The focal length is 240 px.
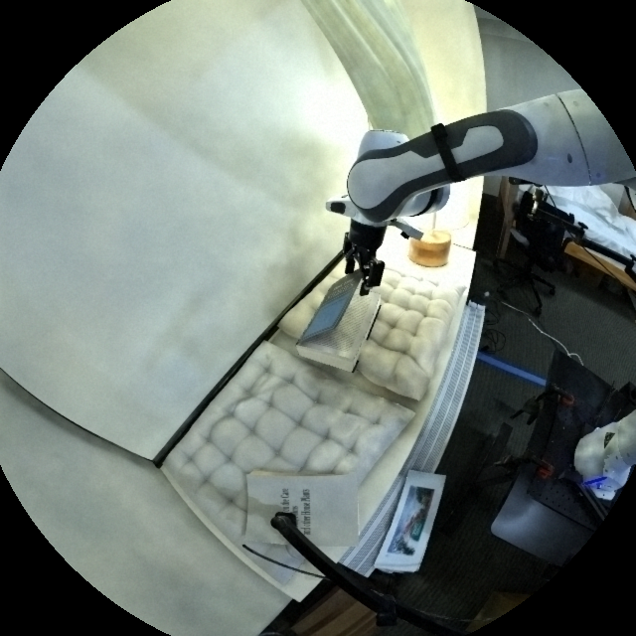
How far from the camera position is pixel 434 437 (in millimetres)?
601

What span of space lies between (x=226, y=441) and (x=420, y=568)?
1.113 metres

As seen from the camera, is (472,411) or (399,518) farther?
(472,411)

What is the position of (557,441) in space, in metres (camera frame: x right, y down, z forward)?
(0.566, 0.292, 0.309)

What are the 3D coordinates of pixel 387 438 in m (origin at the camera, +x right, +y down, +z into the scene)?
(0.136, 0.238, 0.423)

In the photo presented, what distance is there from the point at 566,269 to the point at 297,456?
78.70 inches

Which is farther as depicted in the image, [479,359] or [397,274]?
[479,359]

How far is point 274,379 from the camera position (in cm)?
54.0

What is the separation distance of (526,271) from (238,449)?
7.524 ft

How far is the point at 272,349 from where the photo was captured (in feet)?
1.979

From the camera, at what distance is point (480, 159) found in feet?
0.517

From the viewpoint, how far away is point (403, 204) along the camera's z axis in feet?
0.853

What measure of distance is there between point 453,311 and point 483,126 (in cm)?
54.0

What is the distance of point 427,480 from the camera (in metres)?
0.517

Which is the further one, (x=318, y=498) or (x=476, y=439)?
(x=476, y=439)

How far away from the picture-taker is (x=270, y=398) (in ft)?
1.690

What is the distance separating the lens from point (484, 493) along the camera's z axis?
2.511ft
